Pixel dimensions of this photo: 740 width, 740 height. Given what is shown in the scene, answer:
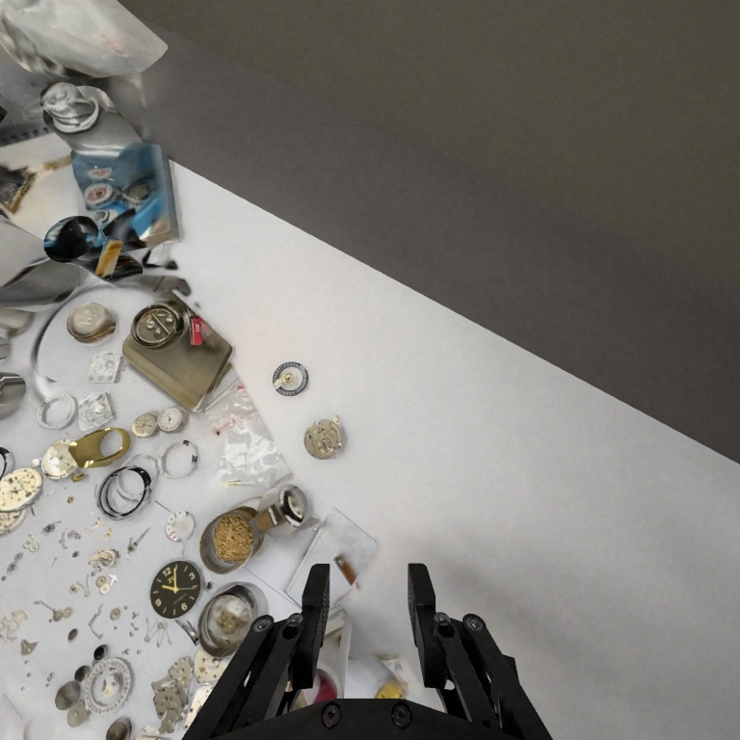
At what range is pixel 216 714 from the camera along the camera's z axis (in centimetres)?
6.3

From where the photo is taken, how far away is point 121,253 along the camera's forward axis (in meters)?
0.197

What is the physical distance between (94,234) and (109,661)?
0.889 feet

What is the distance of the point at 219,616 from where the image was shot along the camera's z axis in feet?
0.502

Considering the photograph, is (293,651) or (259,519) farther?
(259,519)

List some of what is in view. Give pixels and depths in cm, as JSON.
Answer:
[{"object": "black watch dial", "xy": [170, 603], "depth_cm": 15.6}, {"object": "main plate", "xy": [329, 435], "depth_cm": 17.7}, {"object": "blue box", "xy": [119, 198], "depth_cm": 22.0}, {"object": "short round cylinder", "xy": [91, 324], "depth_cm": 19.3}, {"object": "olive tray", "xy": [159, 354], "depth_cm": 19.2}]

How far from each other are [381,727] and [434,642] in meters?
0.032

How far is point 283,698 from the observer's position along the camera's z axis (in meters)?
0.079

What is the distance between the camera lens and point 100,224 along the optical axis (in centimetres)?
21.7

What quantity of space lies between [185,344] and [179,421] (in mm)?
56

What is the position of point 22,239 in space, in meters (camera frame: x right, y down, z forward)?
(-0.229, -0.086, 0.173)

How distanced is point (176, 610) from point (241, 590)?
3.9cm

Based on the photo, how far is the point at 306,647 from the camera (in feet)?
0.267

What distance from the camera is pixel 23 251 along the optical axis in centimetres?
17.2

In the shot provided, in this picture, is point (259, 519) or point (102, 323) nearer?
point (259, 519)

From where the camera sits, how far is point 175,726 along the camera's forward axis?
0.470 feet

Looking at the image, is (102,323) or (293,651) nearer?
(293,651)

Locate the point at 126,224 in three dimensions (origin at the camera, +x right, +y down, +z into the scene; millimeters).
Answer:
(-200, -120, 216)
